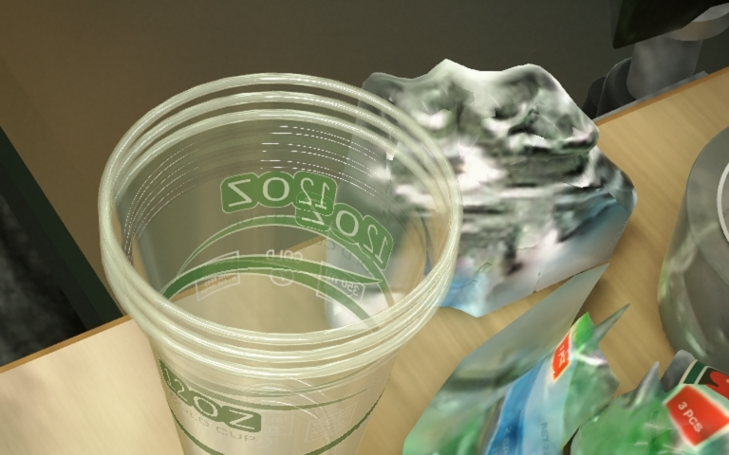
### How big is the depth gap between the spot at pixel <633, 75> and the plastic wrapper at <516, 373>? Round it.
About 0.17 m.

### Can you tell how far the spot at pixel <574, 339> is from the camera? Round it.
About 0.57 m.

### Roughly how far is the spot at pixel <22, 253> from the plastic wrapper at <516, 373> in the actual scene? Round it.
About 1.49 m.

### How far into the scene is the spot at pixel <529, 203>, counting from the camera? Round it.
About 0.60 m.

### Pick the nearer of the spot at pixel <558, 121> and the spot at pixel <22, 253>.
The spot at pixel <558, 121>.

